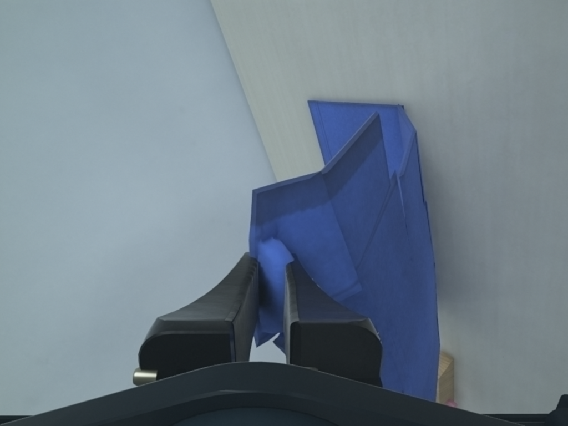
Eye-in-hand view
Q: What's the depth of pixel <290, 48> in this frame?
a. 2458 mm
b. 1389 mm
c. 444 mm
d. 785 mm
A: c.
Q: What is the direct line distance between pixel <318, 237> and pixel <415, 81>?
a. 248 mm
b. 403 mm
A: a.
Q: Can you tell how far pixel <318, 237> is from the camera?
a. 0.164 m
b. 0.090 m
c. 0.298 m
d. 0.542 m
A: a.
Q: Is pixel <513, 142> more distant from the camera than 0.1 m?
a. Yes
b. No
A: a.
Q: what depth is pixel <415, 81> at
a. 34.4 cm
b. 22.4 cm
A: a.
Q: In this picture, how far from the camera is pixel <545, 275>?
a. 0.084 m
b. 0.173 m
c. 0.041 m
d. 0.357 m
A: d.
